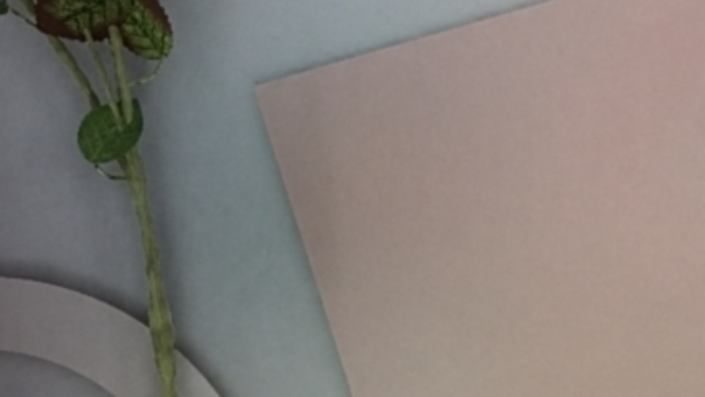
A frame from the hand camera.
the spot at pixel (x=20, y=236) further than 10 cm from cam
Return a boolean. true
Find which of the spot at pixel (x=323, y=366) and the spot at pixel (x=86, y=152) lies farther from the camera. spot at pixel (x=323, y=366)
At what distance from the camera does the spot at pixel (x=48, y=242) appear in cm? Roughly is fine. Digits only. 22
